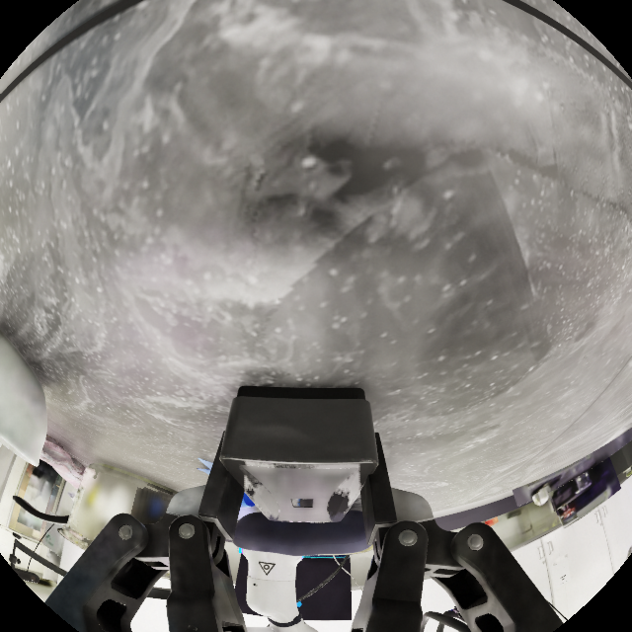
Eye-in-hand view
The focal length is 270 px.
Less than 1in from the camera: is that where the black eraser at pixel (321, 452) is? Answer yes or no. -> no
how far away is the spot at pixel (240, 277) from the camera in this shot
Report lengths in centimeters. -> about 6.5cm
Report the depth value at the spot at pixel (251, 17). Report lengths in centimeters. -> about 2.8cm
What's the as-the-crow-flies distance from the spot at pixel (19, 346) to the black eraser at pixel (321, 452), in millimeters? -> about 170mm
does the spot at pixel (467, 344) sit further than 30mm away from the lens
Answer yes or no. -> yes
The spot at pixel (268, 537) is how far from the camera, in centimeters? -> about 20.0cm
